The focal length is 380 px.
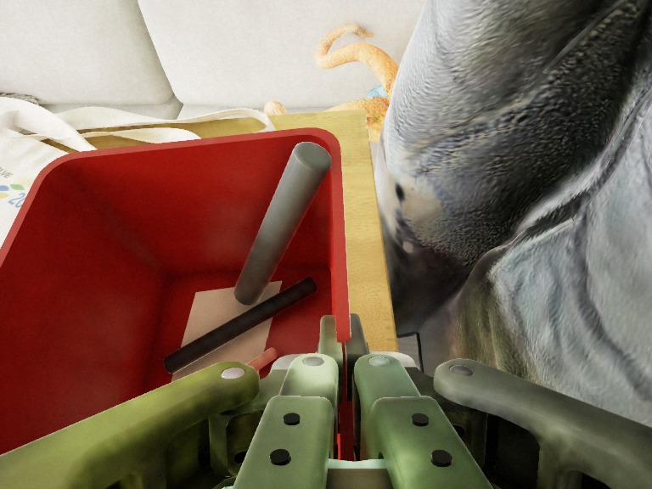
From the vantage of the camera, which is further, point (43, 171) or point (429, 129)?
point (429, 129)

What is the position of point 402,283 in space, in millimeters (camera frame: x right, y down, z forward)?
(80, 41, 401)

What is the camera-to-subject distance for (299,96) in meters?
1.13

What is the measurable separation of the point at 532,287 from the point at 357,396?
19.2 cm

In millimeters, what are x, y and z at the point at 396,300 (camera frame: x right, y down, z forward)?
(78, 61, 424)

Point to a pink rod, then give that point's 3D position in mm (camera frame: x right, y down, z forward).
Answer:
(272,353), at (-27, 56, 198)

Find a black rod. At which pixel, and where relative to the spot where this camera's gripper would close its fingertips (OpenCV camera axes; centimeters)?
(252, 315), offset (-4.4, 0.3, 6.6)

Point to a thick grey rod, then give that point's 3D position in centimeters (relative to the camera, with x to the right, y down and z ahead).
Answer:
(291, 212), at (-1.4, -1.3, 15.9)

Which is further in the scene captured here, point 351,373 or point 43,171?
point 43,171

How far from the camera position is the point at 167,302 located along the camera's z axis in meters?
0.23

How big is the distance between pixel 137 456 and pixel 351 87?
3.717 ft

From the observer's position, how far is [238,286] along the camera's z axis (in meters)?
0.21

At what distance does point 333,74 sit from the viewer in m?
1.06

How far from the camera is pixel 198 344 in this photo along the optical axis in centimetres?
20.0

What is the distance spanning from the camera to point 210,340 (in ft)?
0.66

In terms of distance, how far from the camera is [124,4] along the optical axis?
1.03 m

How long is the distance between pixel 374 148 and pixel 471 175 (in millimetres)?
810

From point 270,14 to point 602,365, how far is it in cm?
105.3

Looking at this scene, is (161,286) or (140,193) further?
(161,286)

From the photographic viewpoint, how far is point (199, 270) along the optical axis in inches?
9.27
